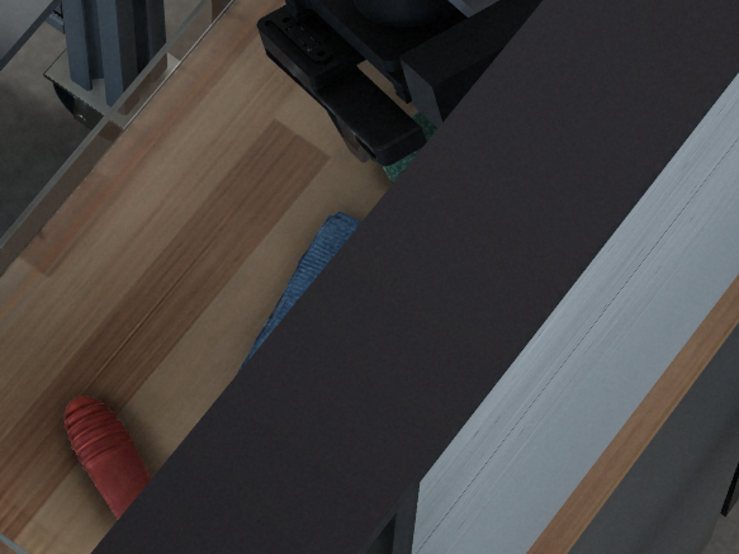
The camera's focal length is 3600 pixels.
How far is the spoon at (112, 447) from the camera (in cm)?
144.0
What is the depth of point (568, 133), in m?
1.121
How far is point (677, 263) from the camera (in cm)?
136.8
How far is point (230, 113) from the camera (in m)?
1.550
